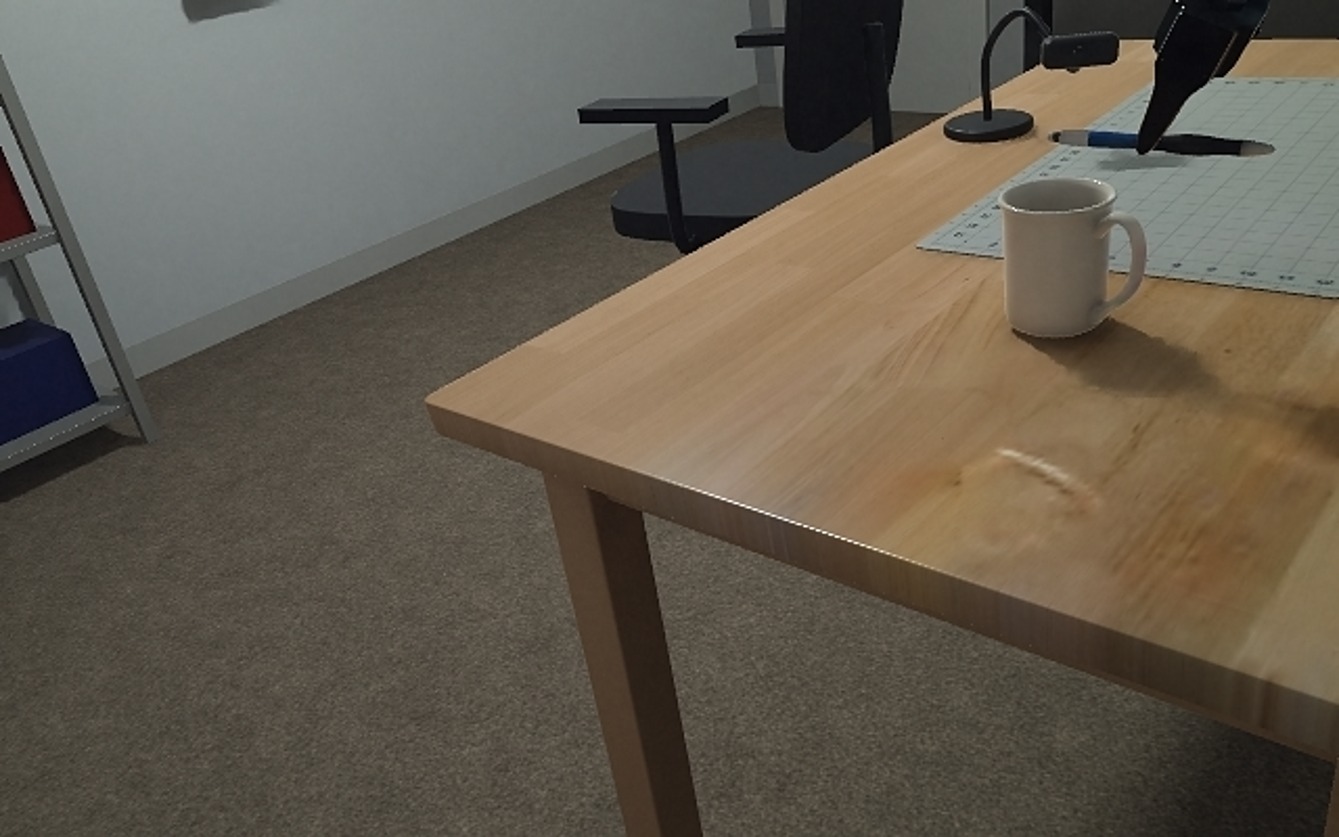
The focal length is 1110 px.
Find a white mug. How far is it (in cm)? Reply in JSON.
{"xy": [1042, 216], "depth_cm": 73.9}
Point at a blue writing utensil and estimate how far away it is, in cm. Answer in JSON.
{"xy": [1183, 143], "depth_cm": 69.1}
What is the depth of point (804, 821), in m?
1.372
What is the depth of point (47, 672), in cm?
188.1
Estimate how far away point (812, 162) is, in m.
2.192
